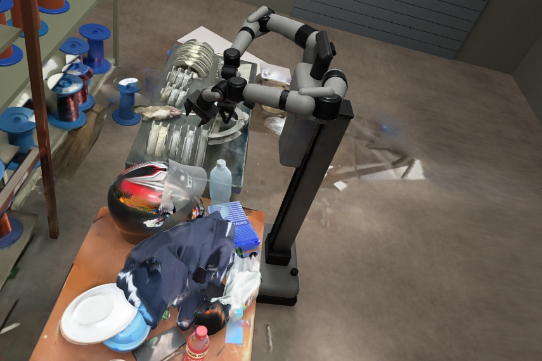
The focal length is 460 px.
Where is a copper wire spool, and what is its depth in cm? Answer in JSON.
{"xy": [72, 116], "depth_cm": 299.6}
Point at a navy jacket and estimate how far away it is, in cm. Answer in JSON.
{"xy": [154, 277], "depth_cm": 144.6}
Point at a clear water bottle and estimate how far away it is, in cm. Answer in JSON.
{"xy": [220, 204], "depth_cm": 174.0}
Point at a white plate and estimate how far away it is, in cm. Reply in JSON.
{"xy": [96, 313], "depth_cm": 137.0}
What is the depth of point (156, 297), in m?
1.438
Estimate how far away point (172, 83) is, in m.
2.100
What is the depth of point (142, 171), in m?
1.536
